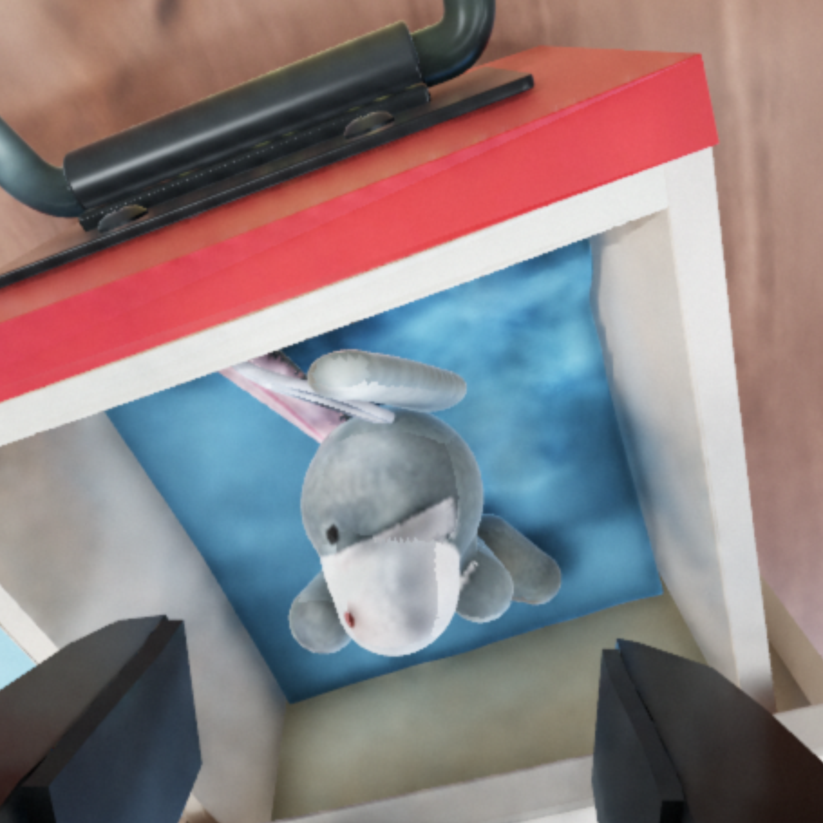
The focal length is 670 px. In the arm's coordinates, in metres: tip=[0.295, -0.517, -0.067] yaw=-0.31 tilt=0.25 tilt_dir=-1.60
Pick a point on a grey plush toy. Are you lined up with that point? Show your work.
Grey plush toy: pixel (407, 521)
Spot straight below the gripper: (390, 599)
Gap right in the picture ≈ 0.004 m
Gap up in the picture ≈ 0.008 m
Picture right, in the arm's axes = (cos(yaw), sin(yaw)) = (cos(-0.31), sin(-0.31)) = (0.952, -0.305)
Picture up, in the arm's axes = (-sin(yaw), cos(yaw)) = (0.305, 0.952)
Move = gap right × picture right + gap up × picture up = 0.004 × (0.952, -0.305) + 0.008 × (0.305, 0.952) = (0.006, 0.006) m
Target = tip + move = (0.295, -0.517) + (0.006, 0.006) = (0.301, -0.511) m
Distance to move = √(0.006² + 0.006²) = 0.008 m
Lined up (within 0.02 m)? 0.008 < 0.02, so yes
